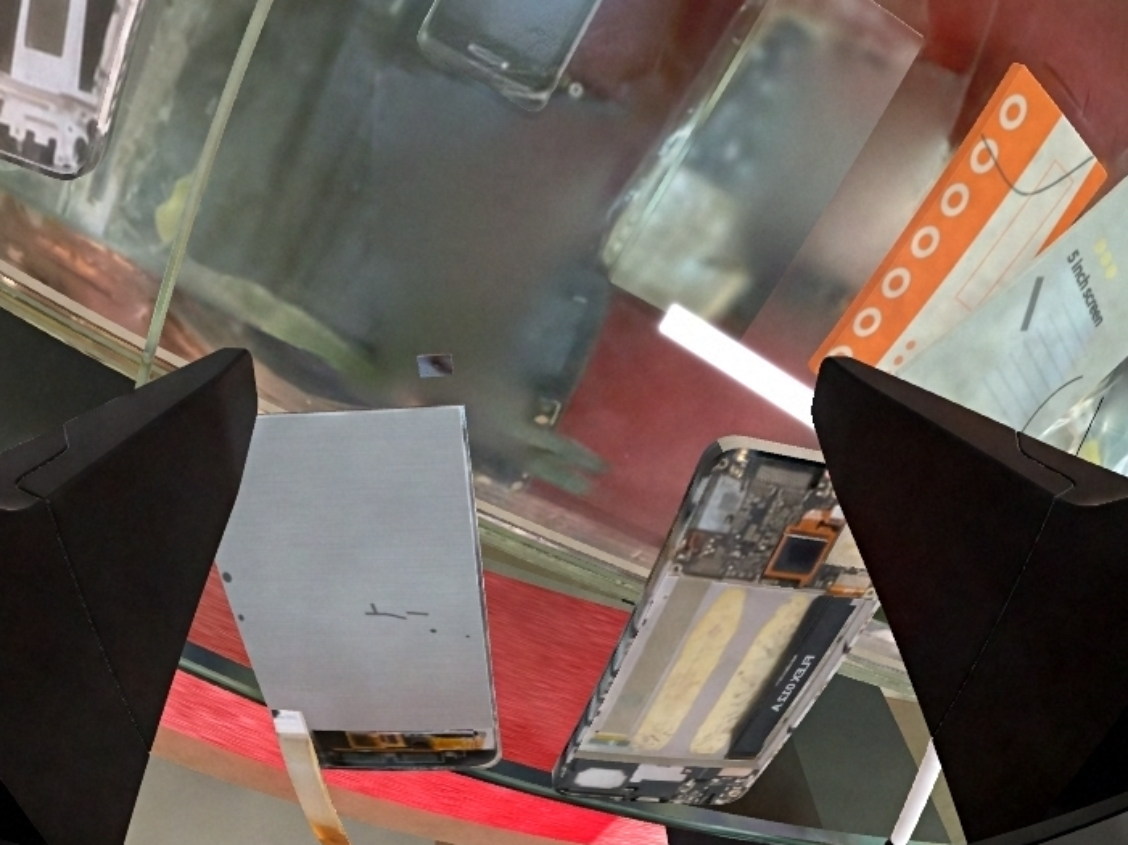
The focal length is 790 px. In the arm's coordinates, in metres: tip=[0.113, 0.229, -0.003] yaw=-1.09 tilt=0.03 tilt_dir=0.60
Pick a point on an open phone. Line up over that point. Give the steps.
Open phone: at (724, 641)
Where the gripper would land: (527, 270)
Offset right in the image: about 0.058 m
Offset up in the image: about -0.103 m
Image right, in the arm's axes = (cos(yaw), sin(yaw)) = (cos(-1.09), sin(-1.09)) = (0.462, -0.887)
Image up, in the arm's axes = (-sin(yaw), cos(yaw)) = (0.887, 0.462)
Move = offset right * image right + offset up * image up = 0.058 * (0.462, -0.887) + (-0.103) * (0.887, 0.462) = (-0.065, -0.099) m
Target = tip + move = (0.113, 0.229) + (-0.065, -0.099) = (0.048, 0.130) m
Length of the move = sqrt((-0.065)^2 + (-0.099)^2) = 0.118 m
Already lined up (within 0.02 m)? 0.118 >= 0.02, so no
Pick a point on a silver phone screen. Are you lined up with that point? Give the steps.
Silver phone screen: at (386, 683)
Where the gripper would land: (527, 270)
Offset right in the image: about -0.034 m
Offset up in the image: about -0.120 m
Image right, in the arm's axes = (cos(yaw), sin(yaw)) = (cos(-1.09), sin(-1.09)) = (0.462, -0.887)
Image up, in the arm's axes = (-sin(yaw), cos(yaw)) = (0.887, 0.462)
Move = offset right * image right + offset up * image up = -0.034 * (0.462, -0.887) + (-0.120) * (0.887, 0.462) = (-0.122, -0.025) m
Target = tip + move = (0.113, 0.229) + (-0.122, -0.025) = (-0.009, 0.204) m
Length of the move = sqrt((-0.122)^2 + (-0.025)^2) = 0.125 m
Lined up (within 0.02 m)? 0.125 >= 0.02, so no
